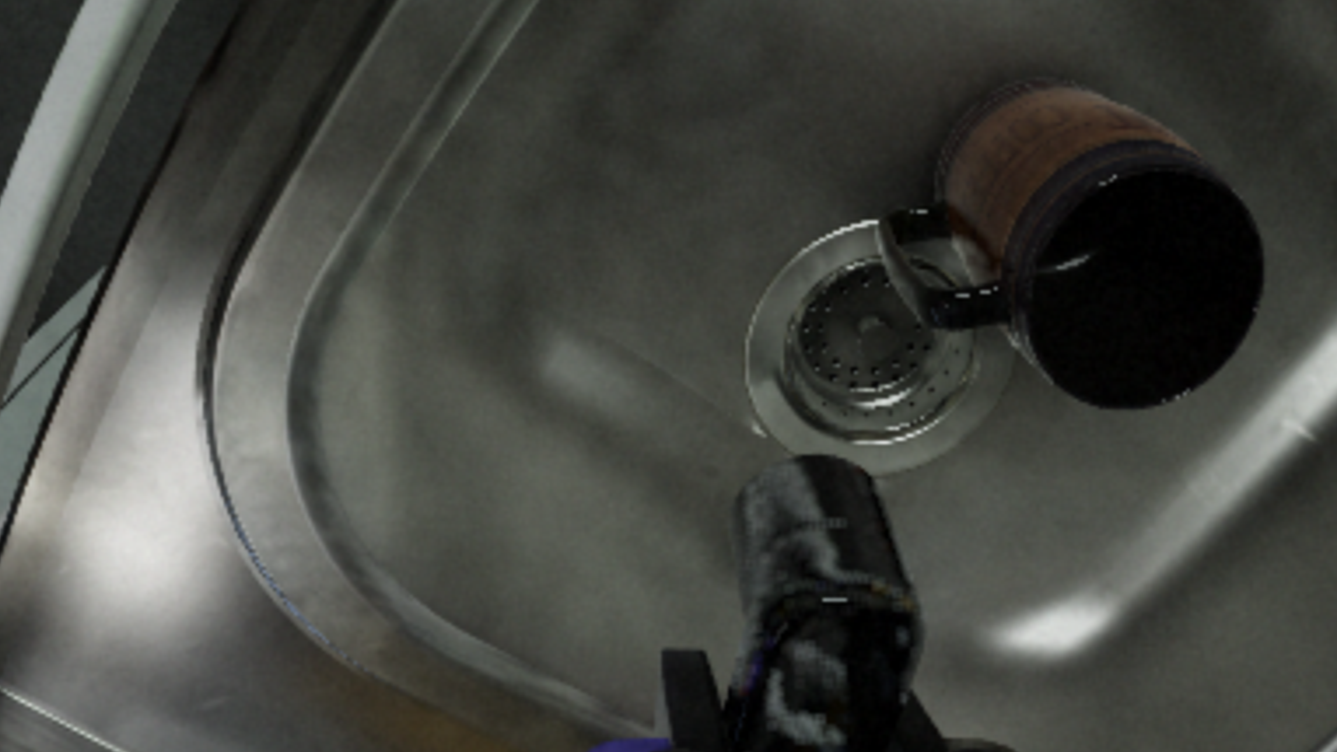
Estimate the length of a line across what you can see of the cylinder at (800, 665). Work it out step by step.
Real span ≈ 2.3 cm
Endpoints: (735, 663), (916, 669)
Span in the image = √((916 - 735)² + (669 - 663)²) = 181 px
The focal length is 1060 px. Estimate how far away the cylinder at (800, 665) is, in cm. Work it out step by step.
Distance from the camera = focal length × real span / span in the image = 1060 × 2.3 / 181 = 13.5 cm
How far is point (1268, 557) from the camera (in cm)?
42.1
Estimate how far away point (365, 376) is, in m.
0.316
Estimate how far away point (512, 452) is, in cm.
39.6
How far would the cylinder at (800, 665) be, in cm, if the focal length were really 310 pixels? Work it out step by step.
Distance from the camera = focal length × real span / span in the image = 310 × 2.3 / 181 = 3.9 cm
